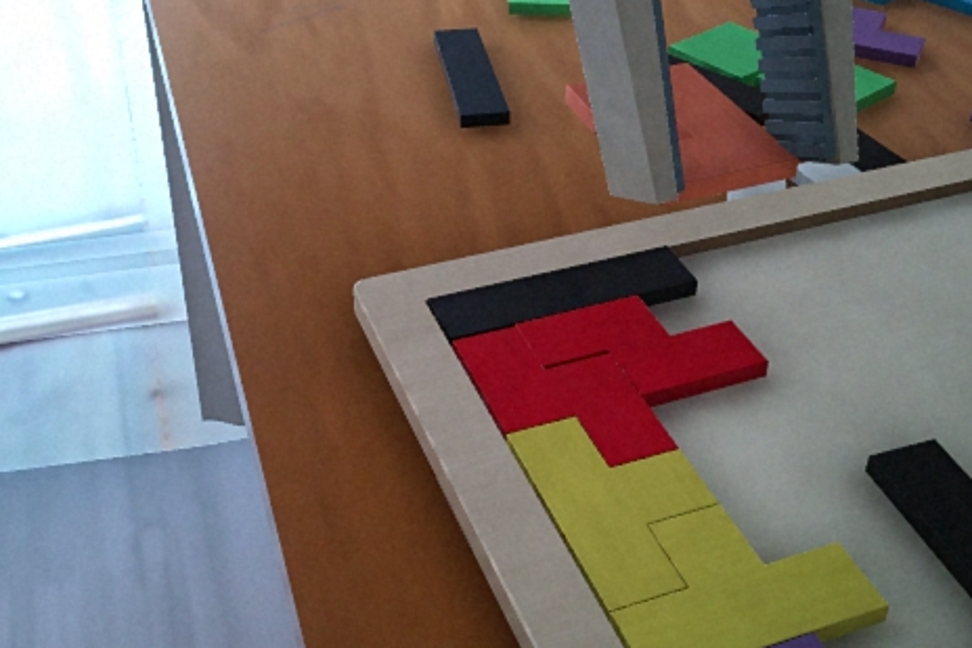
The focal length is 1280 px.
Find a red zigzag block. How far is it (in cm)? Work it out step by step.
Location: (610, 416)
Endpoints: (467, 374), (659, 421)
Apparent size = √((659 - 467)² + (421 - 374)²) = 198 px
Actual size ≈ 4.0 cm
Depth = focal length · actual size / apparent size = 1280 · 4.0 / 198 = 25.9 cm
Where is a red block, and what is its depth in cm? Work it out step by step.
Location: (734, 363)
Endpoints: (526, 320), (749, 380)
Apparent size = √((749 - 526)² + (380 - 320)²) = 231 px
Actual size ≈ 4.8 cm
Depth = focal length · actual size / apparent size = 1280 · 4.8 / 231 = 26.6 cm
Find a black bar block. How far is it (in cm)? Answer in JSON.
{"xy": [960, 525], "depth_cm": 22.8}
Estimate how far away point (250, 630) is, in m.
1.124
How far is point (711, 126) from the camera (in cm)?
26.2
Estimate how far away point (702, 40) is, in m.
0.412
